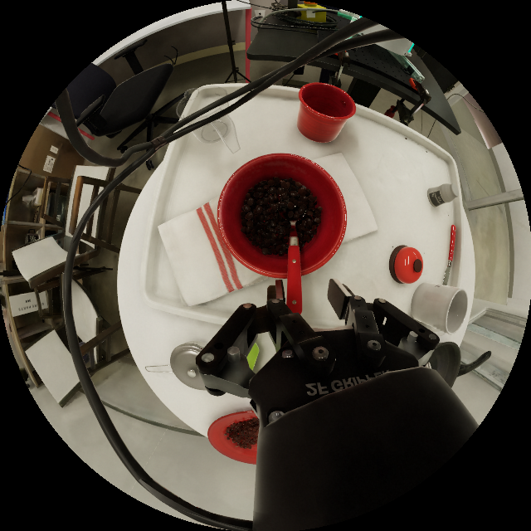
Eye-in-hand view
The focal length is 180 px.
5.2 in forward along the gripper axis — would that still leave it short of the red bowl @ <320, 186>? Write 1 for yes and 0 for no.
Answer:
0
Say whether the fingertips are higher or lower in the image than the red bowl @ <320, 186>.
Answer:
lower
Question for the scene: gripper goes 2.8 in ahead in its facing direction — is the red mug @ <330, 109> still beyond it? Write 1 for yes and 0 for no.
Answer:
1
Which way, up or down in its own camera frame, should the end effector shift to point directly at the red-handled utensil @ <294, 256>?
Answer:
up
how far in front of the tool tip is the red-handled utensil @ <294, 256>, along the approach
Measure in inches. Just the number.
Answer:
2.2
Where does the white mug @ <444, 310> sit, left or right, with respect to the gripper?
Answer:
right
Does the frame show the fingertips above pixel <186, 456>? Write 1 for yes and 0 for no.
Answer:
1
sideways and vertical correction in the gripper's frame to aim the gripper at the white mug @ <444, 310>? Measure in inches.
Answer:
9.7 to the right, 2.1 down
